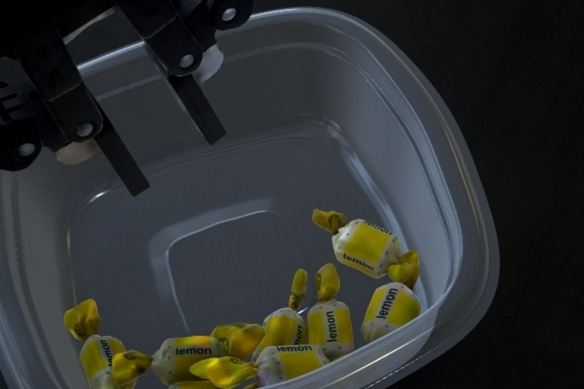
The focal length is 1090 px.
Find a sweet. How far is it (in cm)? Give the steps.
Location: (357, 237)
Edges: (351, 266), (371, 223)
Size in the image = sqrt((371 - 351)^2 + (266 - 223)^2) = 47 px
True size ≈ 1.8 cm
Depth = focal length * true size / size in the image = 1090 * 1.8 / 47 = 41.7 cm
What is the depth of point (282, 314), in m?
0.40
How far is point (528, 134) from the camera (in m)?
0.46
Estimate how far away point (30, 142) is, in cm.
30.6
